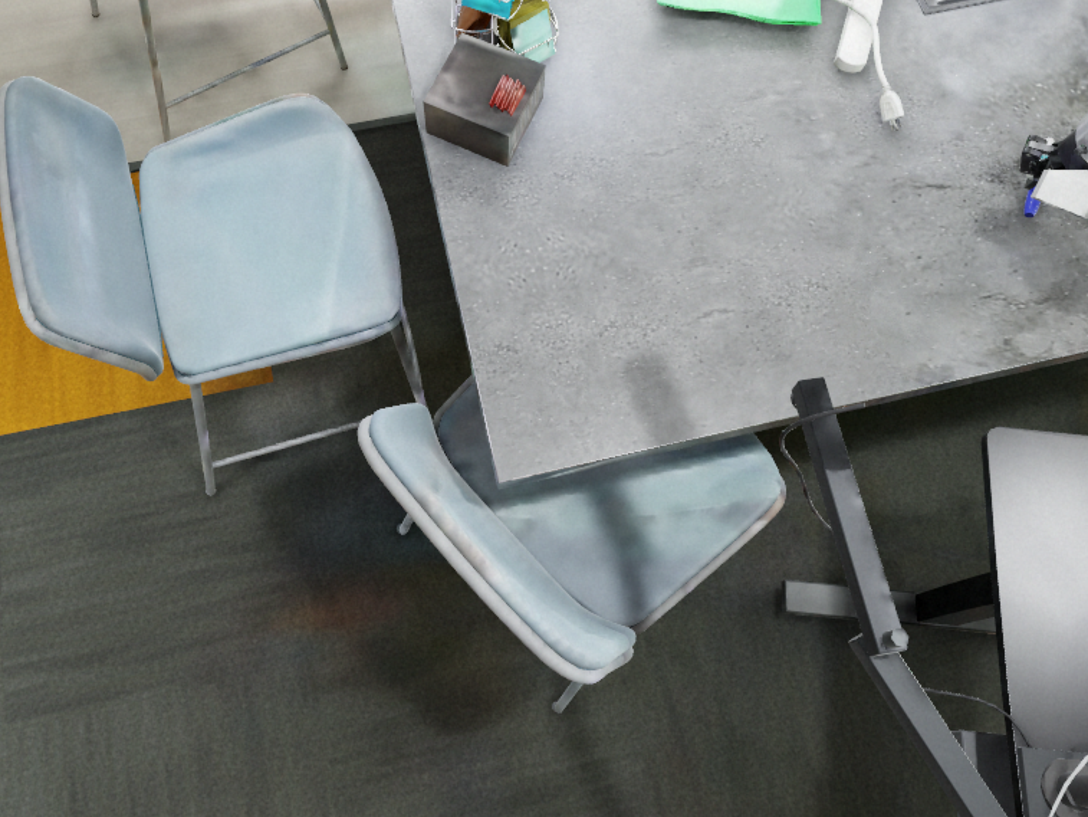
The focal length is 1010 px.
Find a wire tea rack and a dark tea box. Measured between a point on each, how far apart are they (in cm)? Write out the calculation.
Wire tea rack: at (495, 26), depth ≈ 150.6 cm
Dark tea box: at (482, 74), depth ≈ 138.3 cm
Difference in the image plane ≈ 9.8 cm
Depth difference = 150.6 − 138.3 = 12.3 cm
Distance = √(difference in the image plane² + depth difference²) = √(9.8² + 12.3²) = 15.7 cm
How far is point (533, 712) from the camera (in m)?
2.036
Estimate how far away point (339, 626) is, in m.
2.091
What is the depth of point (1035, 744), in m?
1.142
